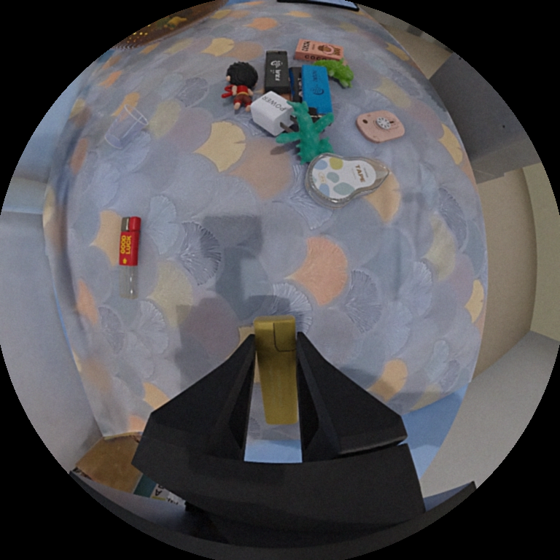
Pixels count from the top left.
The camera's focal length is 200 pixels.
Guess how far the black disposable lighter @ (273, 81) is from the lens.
about 4.8 inches
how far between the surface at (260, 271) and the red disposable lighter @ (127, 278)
about 5.0 inches
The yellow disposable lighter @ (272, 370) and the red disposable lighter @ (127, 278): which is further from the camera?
the red disposable lighter
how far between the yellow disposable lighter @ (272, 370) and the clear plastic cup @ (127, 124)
about 10.1 inches
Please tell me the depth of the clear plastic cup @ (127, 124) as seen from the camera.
about 4.4 inches
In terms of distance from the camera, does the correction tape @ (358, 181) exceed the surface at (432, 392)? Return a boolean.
false
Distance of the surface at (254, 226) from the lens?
about 5.9 inches
